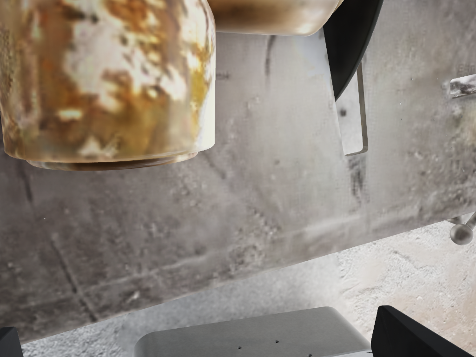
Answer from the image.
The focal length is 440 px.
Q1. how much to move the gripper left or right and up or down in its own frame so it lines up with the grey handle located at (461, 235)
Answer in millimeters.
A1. Right 263 mm, down 167 mm

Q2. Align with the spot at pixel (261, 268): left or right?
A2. Right

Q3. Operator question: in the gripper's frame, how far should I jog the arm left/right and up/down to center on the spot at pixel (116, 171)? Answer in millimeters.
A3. Left 45 mm, down 10 mm

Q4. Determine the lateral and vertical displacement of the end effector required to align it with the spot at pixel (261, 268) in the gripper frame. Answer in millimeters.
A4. Right 31 mm, down 74 mm

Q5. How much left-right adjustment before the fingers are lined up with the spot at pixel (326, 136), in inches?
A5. Right 2.8 in

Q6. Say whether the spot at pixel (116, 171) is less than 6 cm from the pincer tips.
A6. No

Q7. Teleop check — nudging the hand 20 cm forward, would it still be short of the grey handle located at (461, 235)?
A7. Yes

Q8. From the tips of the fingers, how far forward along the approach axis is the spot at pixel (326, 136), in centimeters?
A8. 14.9 cm

